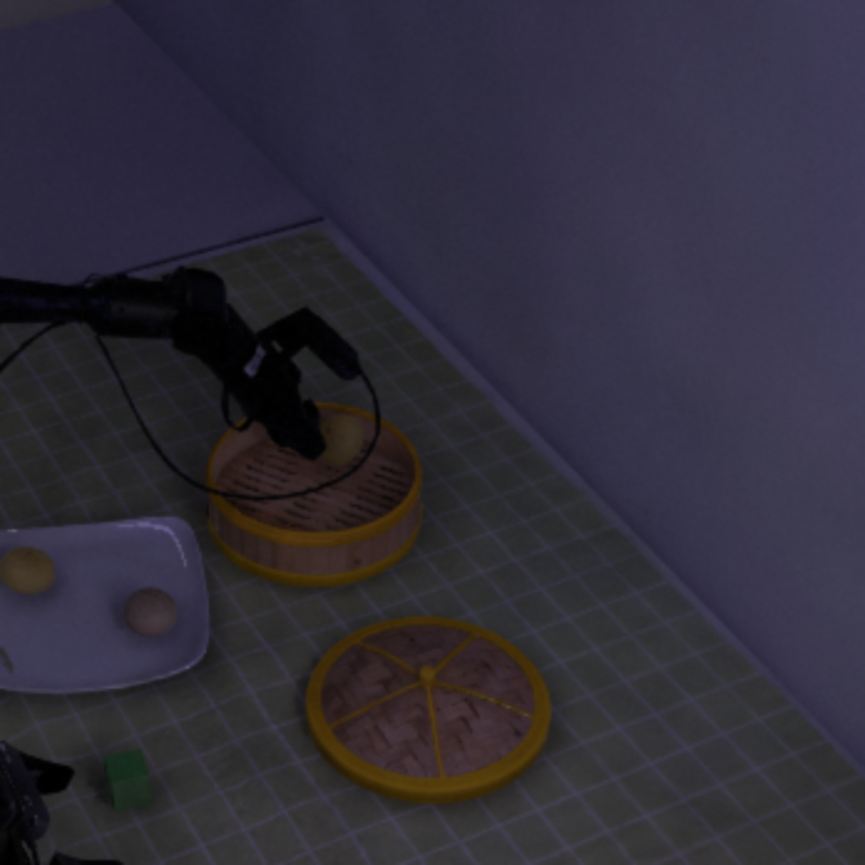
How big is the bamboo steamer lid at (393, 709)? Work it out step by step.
Actual size: about 22.0 cm
Edges: (306, 709), (551, 709)
Size in pixels = 551 - 306 = 245 px
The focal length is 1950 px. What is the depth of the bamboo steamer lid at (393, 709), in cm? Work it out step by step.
Distance from the camera = focal length * actual size / size in pixels = 1950 * 22.0 / 245 = 175.1 cm
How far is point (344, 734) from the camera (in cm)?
174.4
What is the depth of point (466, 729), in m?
1.729
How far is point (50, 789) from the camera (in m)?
1.573
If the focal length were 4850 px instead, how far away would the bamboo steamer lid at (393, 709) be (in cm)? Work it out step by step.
Distance from the camera = focal length * actual size / size in pixels = 4850 * 22.0 / 245 = 435.5 cm
